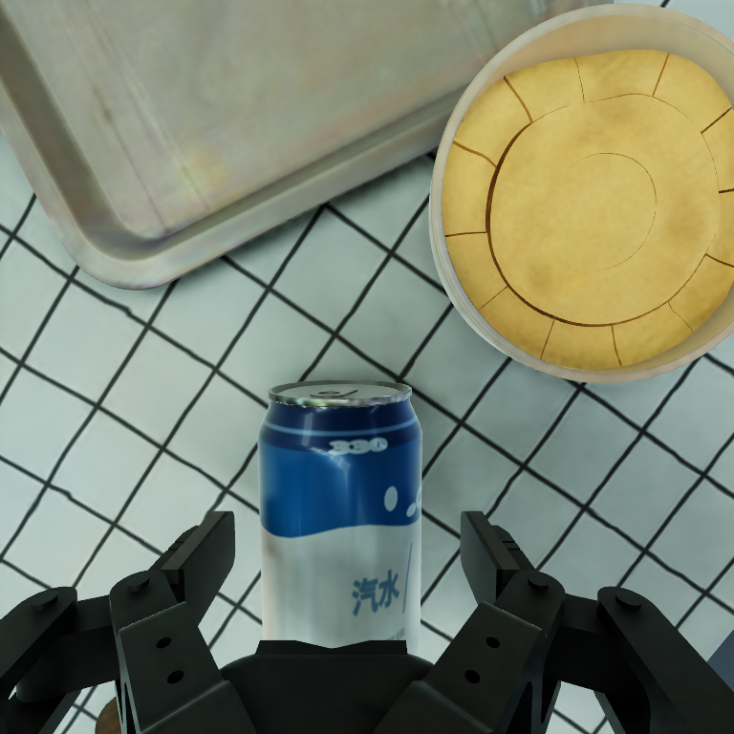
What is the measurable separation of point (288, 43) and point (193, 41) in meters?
0.041

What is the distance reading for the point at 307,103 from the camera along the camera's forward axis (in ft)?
0.525

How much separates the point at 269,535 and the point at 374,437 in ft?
0.168

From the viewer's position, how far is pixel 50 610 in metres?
0.082

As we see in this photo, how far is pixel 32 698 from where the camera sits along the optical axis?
80mm

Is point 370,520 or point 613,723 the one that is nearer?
point 613,723

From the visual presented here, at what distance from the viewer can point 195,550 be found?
0.107 meters

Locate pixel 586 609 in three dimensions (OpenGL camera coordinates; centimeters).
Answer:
(5.4, -6.0, -8.9)

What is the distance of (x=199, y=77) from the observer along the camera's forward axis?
0.159m

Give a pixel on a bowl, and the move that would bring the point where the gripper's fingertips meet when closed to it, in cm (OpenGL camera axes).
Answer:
(641, 31), offset (9.5, 17.0, 2.7)

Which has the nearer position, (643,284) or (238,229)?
(643,284)

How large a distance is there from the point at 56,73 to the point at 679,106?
24.6 cm

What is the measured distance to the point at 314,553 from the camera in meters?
0.114

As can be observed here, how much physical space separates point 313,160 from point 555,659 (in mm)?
192

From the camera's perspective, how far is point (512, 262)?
5.12 inches

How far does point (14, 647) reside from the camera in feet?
0.237

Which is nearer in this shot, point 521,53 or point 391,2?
point 521,53

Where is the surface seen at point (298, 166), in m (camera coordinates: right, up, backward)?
(-0.031, 0.090, -0.162)
